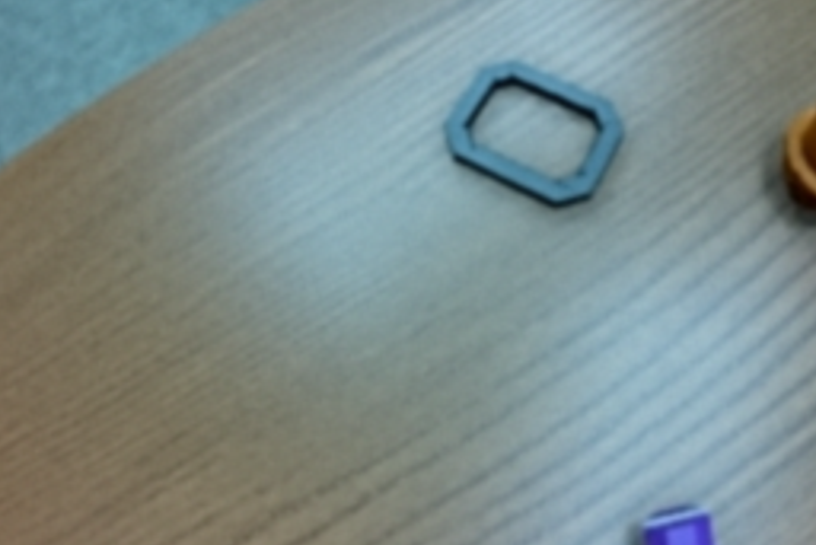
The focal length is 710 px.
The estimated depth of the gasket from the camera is 23.9cm.
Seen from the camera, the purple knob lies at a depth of 17.6cm.
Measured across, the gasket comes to 5.8cm.
